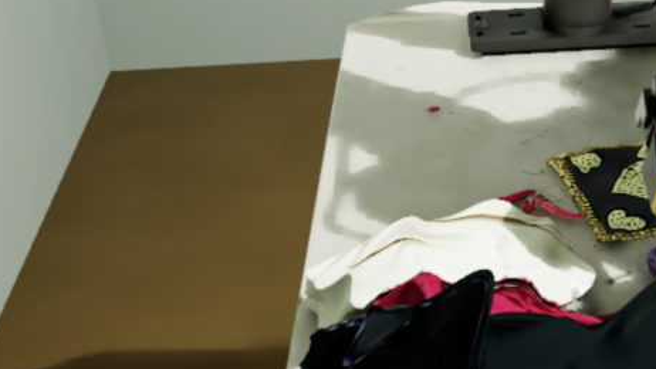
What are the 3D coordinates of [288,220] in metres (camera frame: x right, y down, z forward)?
(-0.071, 0.066, 2.311)

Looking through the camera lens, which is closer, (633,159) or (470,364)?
(470,364)

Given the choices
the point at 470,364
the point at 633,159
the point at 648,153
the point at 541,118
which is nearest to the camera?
the point at 470,364

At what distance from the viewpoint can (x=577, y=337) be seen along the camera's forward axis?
26.18 inches

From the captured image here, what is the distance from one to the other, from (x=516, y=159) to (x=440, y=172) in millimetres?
61

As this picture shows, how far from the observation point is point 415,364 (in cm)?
64.2

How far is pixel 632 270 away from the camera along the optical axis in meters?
0.843

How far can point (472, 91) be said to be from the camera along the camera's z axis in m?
1.085

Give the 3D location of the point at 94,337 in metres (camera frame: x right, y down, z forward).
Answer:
(-0.379, 0.249, 2.071)

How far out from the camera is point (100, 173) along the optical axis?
2.526 m

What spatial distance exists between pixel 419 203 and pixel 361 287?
0.644ft

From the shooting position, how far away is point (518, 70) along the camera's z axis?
1.111 metres

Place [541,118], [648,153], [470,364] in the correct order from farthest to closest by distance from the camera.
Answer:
1. [541,118]
2. [648,153]
3. [470,364]

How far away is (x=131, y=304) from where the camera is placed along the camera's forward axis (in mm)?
2138

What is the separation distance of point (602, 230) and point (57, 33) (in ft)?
6.087

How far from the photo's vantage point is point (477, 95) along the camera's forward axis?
107.8 cm

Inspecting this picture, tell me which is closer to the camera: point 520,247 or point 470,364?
point 470,364

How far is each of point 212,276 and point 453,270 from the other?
1.444 metres

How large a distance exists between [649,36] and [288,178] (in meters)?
1.379

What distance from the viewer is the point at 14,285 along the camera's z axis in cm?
222.0

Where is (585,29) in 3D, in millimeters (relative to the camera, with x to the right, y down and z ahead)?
(229, -138, 1116)

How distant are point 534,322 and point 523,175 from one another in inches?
10.90

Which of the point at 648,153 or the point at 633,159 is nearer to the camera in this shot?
the point at 648,153
